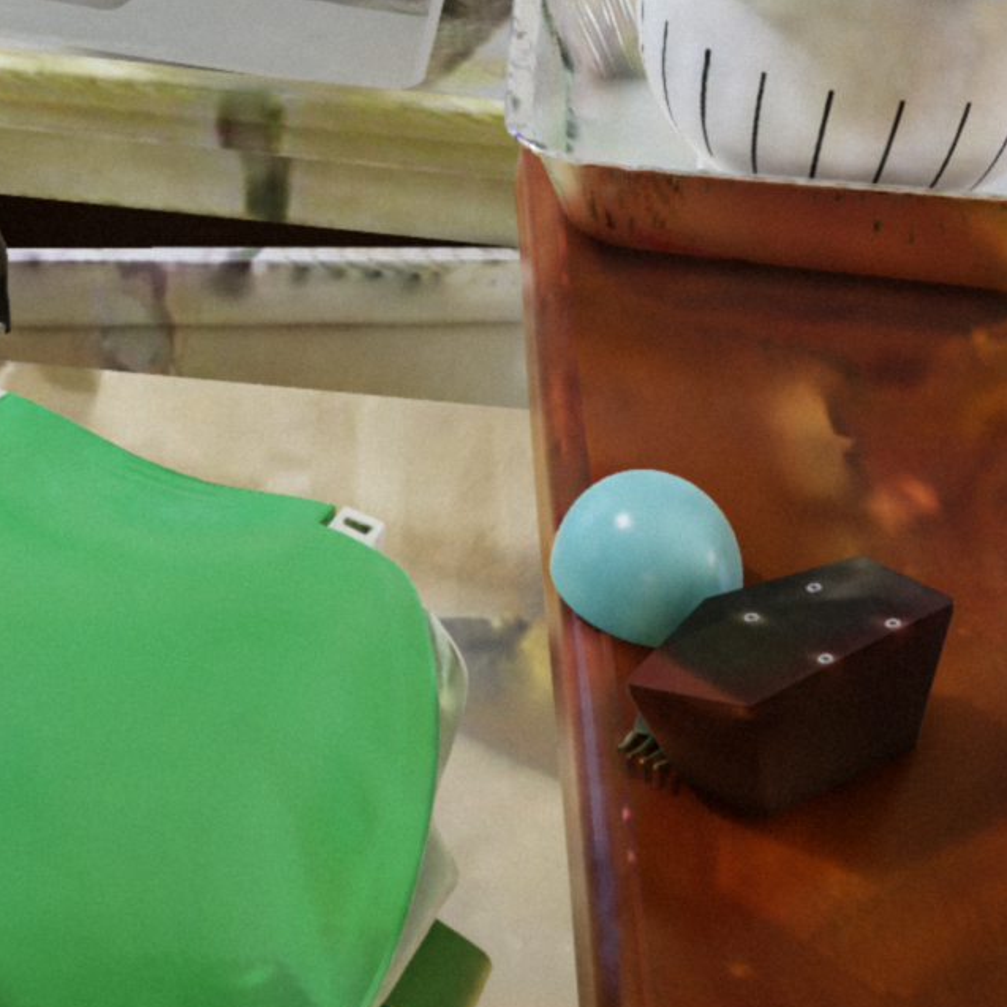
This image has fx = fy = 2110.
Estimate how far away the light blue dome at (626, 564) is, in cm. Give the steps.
True size ≈ 6.3 cm
Edges: (569, 605), (714, 503)
Size in pixels = √((714 − 569)² + (605 − 503)²) = 177 px
Distance from the camera = focal length × true size ÷ size in pixels = 2110 × 6.3 ÷ 177 = 75.1 cm
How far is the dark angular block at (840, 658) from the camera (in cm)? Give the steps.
True size ≈ 10.5 cm
Edges: (659, 745), (953, 605)
Size in pixels = √((953 − 659)² + (745 − 605)²) = 326 px
Distance from the camera = focal length × true size ÷ size in pixels = 2110 × 10.5 ÷ 326 = 68.0 cm
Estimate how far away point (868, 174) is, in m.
0.912
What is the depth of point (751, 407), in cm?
86.6
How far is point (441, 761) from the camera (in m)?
0.594
